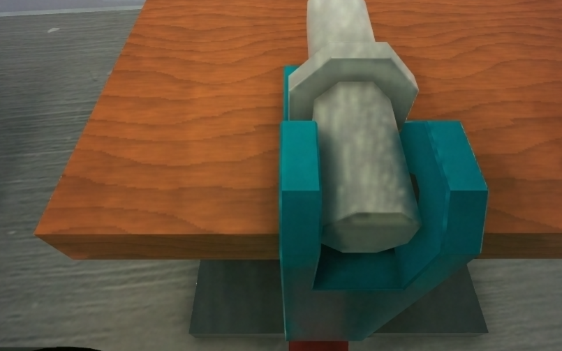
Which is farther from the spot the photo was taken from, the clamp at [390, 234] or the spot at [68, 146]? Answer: That's the spot at [68, 146].
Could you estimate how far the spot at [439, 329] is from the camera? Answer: It's about 15.5cm away.
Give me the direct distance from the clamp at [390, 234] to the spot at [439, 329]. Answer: Around 15.1cm, point to point.
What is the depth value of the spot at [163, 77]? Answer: Roughly 9.0cm.
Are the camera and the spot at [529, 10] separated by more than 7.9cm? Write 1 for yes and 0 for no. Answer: 1
